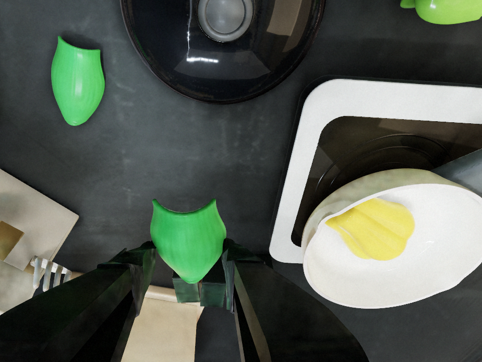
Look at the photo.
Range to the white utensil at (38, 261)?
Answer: Approx. 16.6 cm
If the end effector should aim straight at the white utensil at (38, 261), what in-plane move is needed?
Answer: Left by 9.2 cm; down by 3.0 cm
